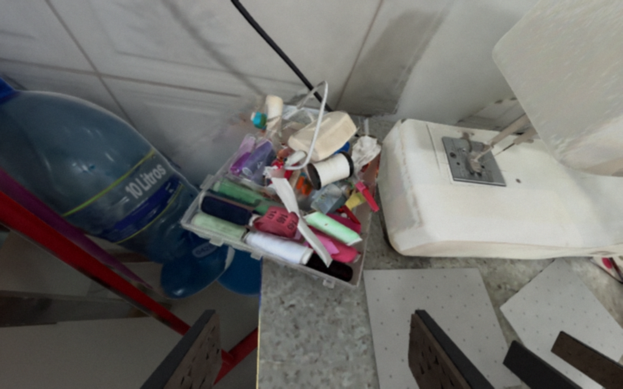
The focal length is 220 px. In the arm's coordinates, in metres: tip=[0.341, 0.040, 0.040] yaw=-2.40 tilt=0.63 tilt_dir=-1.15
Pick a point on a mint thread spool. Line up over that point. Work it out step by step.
Mint thread spool: pixel (317, 216)
Where the gripper would land: (281, 321)
Error right in the picture ~ 0.022 m
Error up in the picture ~ 0.086 m
Picture right, in the arm's axes = (cos(yaw), sin(yaw)) = (cos(-2.40), sin(-2.40)) = (-0.737, -0.675)
Picture up, in the arm's axes = (-sin(yaw), cos(yaw)) = (0.675, -0.737)
Move = error right * picture right + error up * picture up = 0.022 * (-0.737, -0.675) + 0.086 * (0.675, -0.737) = (0.042, -0.078) m
Goal = tip + move = (0.341, 0.040) + (0.042, -0.078) = (0.383, -0.038) m
Distance to move = sqrt(0.042**2 + (-0.078)**2) = 0.089 m
Lined up before the move (within 0.02 m)? 0.089 >= 0.02, so no
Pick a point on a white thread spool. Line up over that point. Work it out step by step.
White thread spool: pixel (267, 241)
Where the gripper would land: (281, 321)
Error right in the picture ~ -0.021 m
Error up in the picture ~ 0.064 m
Picture right, in the arm's axes = (cos(yaw), sin(yaw)) = (cos(-2.40), sin(-2.40)) = (-0.737, -0.675)
Picture up, in the arm's axes = (-sin(yaw), cos(yaw)) = (0.675, -0.737)
Move = error right * picture right + error up * picture up = -0.021 * (-0.737, -0.675) + 0.064 * (0.675, -0.737) = (0.059, -0.033) m
Goal = tip + move = (0.341, 0.040) + (0.059, -0.033) = (0.400, 0.007) m
Distance to move = sqrt(0.059**2 + (-0.033)**2) = 0.068 m
Lined up before the move (within 0.02 m)? 0.068 >= 0.02, so no
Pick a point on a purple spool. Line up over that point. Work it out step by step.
Purple spool: pixel (260, 156)
Where the gripper would land: (281, 321)
Error right in the picture ~ -0.036 m
Error up in the picture ~ 0.150 m
Picture right, in the arm's axes = (cos(yaw), sin(yaw)) = (cos(-2.40), sin(-2.40)) = (-0.737, -0.675)
Picture up, in the arm's axes = (-sin(yaw), cos(yaw)) = (0.675, -0.737)
Move = error right * picture right + error up * picture up = -0.036 * (-0.737, -0.675) + 0.150 * (0.675, -0.737) = (0.128, -0.086) m
Goal = tip + move = (0.341, 0.040) + (0.128, -0.086) = (0.469, -0.046) m
Distance to move = sqrt(0.128**2 + (-0.086)**2) = 0.154 m
Lined up before the move (within 0.02 m)? 0.154 >= 0.02, so no
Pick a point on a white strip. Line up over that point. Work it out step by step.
White strip: pixel (281, 190)
Where the gripper would land: (281, 321)
Error right in the picture ~ -0.014 m
Error up in the picture ~ 0.109 m
Picture right, in the arm's axes = (cos(yaw), sin(yaw)) = (cos(-2.40), sin(-2.40)) = (-0.737, -0.675)
Picture up, in the arm's axes = (-sin(yaw), cos(yaw)) = (0.675, -0.737)
Move = error right * picture right + error up * picture up = -0.014 * (-0.737, -0.675) + 0.109 * (0.675, -0.737) = (0.084, -0.071) m
Goal = tip + move = (0.341, 0.040) + (0.084, -0.071) = (0.425, -0.031) m
Distance to move = sqrt(0.084**2 + (-0.071)**2) = 0.110 m
Lined up before the move (within 0.02 m)? 0.110 >= 0.02, so no
